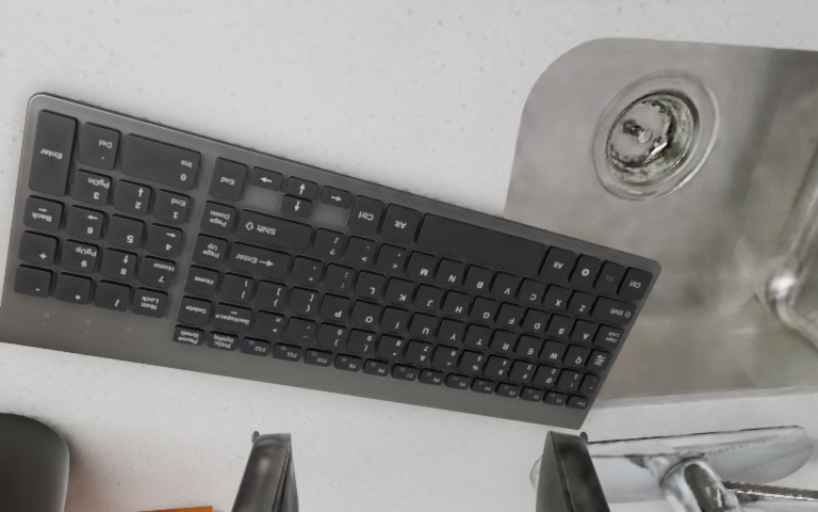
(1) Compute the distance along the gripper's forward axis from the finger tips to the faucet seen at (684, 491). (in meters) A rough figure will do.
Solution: Measured along the approach axis, the fingertips are short of the faucet seen at (684, 491) by 0.24 meters.
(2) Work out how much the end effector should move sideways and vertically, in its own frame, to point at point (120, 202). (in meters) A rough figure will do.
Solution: The in-plane displacement from the gripper axis to point (120, 202) amounts to 0.14 meters left and 0.03 meters down.
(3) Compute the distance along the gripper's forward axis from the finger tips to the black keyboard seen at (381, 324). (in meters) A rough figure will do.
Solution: Measured along the approach axis, the fingertips are short of the black keyboard seen at (381, 324) by 0.21 meters.
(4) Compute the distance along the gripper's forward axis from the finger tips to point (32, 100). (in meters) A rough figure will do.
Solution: Measured along the approach axis, the fingertips are short of point (32, 100) by 0.19 meters.
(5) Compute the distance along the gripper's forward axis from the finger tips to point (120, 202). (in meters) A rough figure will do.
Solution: Measured along the approach axis, the fingertips are short of point (120, 202) by 0.19 meters.
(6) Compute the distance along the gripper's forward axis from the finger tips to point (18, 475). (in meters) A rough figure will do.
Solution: Measured along the approach axis, the fingertips are short of point (18, 475) by 0.15 meters.
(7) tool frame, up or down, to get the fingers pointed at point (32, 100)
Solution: In the gripper's own frame, the vertical direction toward point (32, 100) is up.
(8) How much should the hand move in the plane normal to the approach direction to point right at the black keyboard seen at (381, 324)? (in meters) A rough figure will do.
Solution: To center the black keyboard seen at (381, 324) on the tool axis, the gripper moves 0.02 meters left and 0.12 meters down.
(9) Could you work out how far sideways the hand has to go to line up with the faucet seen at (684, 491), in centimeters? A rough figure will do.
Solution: Centering the tool tip on the faucet seen at (684, 491) calls for a sideways translation of 21 centimeters right.
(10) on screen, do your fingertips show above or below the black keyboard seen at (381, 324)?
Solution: The fingertips appear below the black keyboard seen at (381, 324) in the camera image.
